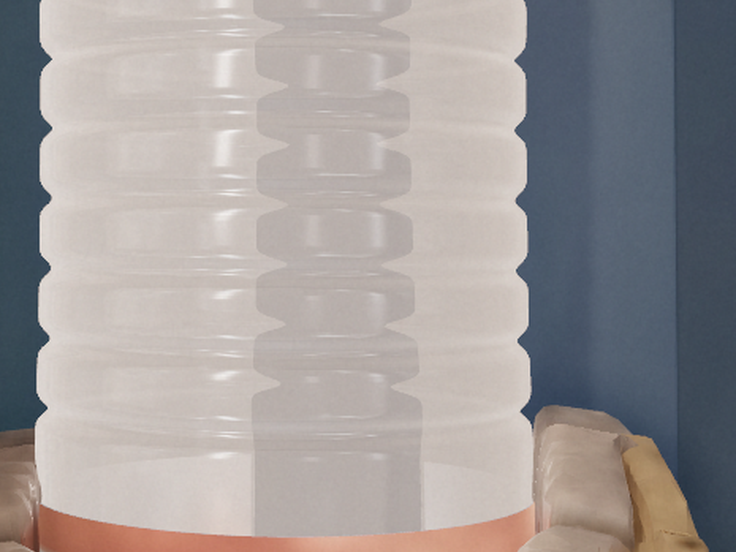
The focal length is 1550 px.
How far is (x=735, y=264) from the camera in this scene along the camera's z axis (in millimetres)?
215

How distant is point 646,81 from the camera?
0.711 feet

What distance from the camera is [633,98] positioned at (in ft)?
0.71

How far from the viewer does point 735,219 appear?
0.704 feet

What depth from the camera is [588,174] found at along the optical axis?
218mm

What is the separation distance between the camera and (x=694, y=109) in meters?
0.21

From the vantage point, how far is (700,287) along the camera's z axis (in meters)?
0.22

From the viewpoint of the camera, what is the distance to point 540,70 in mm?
219

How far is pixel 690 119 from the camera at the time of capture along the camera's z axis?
0.21 m

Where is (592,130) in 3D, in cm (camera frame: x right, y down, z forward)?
(3.2, -2.1, 21.8)
